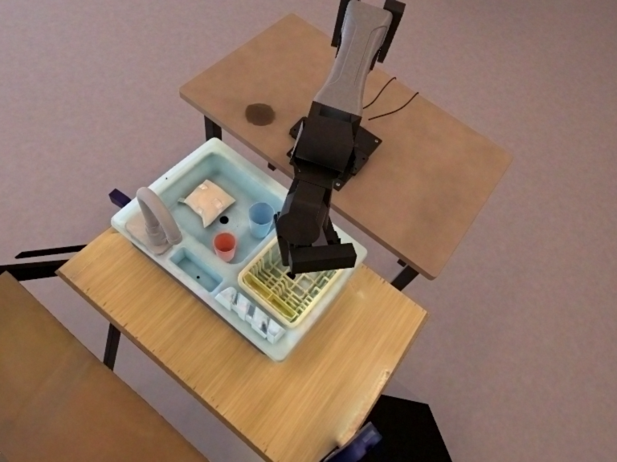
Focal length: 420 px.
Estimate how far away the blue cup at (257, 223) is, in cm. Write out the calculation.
Actual span ≈ 7.3 cm
Edge pixels: (253, 236), (265, 202)
Span in pixels = √((265 - 253)² + (236 - 202)²) = 36 px
Depth = focal length · actual span / span in pixels = 420 · 7.3 / 36 = 85.2 cm
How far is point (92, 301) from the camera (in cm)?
75.0
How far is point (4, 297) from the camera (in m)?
0.643
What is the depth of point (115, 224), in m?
0.722
